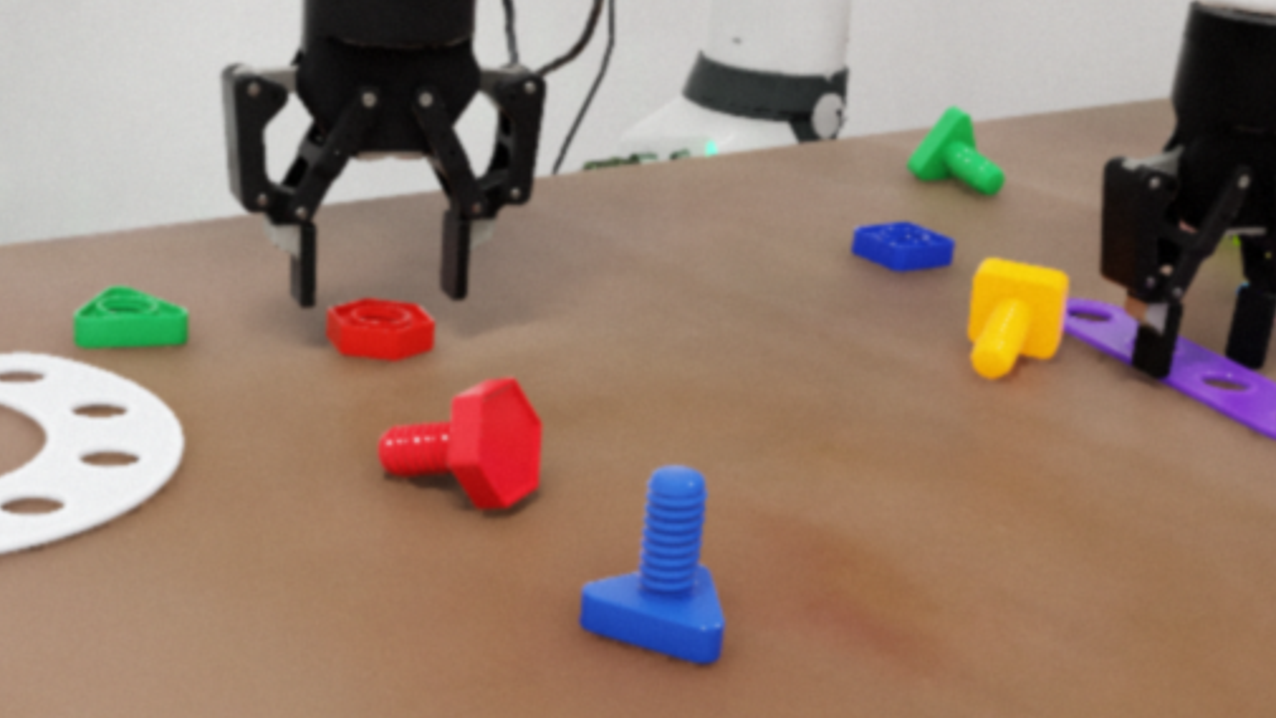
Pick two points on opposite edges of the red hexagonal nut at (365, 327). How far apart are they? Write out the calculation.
True size ≈ 5.0 cm
Endpoints: (326, 323), (434, 335)
Apparent size = sqrt((434 - 326)^2 + (335 - 323)^2) = 109 px
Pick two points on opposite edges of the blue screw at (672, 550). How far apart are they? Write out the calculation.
True size ≈ 6.1 cm
Endpoints: (644, 646), (696, 470)
Apparent size = sqrt((696 - 644)^2 + (646 - 470)^2) = 184 px
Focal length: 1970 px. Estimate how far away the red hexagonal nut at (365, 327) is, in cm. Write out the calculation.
Depth = focal length * true size / apparent size = 1970 * 5.0 / 109 = 90.4 cm
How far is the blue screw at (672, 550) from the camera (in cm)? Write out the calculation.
Depth = focal length * true size / apparent size = 1970 * 6.1 / 184 = 65.3 cm
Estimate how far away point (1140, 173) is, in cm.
88.2
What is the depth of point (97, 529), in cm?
70.7
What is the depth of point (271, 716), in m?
0.597
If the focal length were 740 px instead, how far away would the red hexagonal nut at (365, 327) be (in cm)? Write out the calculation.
Depth = focal length * true size / apparent size = 740 * 5.0 / 109 = 33.9 cm
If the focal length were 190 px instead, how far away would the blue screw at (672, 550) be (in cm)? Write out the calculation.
Depth = focal length * true size / apparent size = 190 * 6.1 / 184 = 6.3 cm
